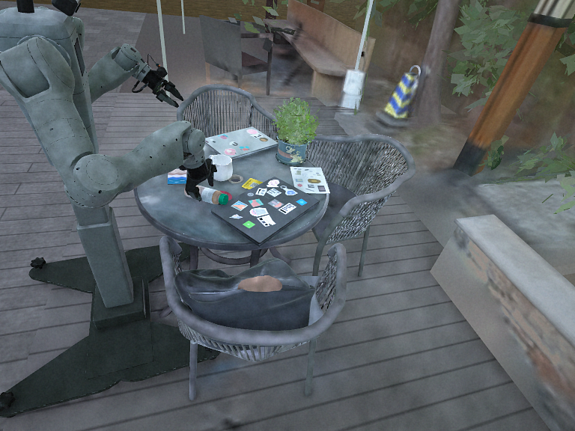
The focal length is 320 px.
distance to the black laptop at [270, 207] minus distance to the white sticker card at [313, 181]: -0.23 m
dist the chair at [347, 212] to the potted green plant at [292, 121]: 0.47 m
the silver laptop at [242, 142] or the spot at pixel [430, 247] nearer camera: the silver laptop at [242, 142]
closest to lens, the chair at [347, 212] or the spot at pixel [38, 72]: the spot at pixel [38, 72]
